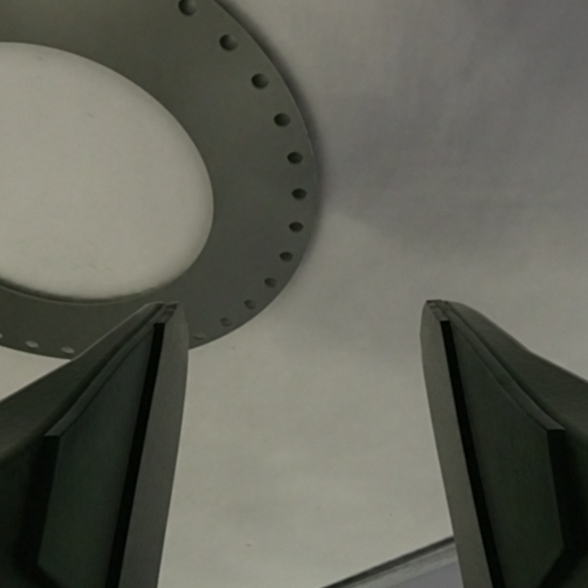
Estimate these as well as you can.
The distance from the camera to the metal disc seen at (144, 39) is 6 inches.
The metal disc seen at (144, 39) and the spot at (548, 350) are 6 inches apart.
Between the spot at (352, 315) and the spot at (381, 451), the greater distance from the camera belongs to the spot at (381, 451).
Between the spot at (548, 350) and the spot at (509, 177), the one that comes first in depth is the spot at (509, 177).
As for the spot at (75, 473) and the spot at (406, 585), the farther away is the spot at (406, 585).
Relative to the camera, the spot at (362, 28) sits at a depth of 6 inches.
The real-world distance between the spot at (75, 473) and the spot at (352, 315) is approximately 6 inches.
